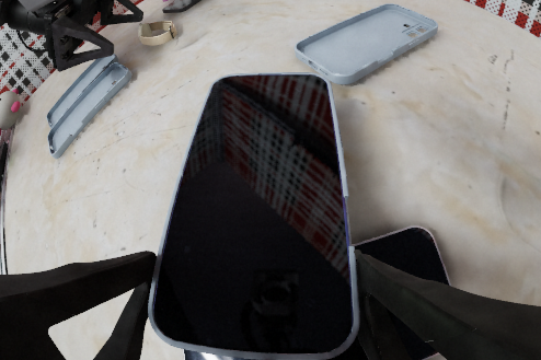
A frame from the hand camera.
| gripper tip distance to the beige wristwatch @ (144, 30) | 37.6 cm |
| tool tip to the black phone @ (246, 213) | 2.6 cm |
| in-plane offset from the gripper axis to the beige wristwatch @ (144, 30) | 19.9 cm to the left, 18.7 cm up |
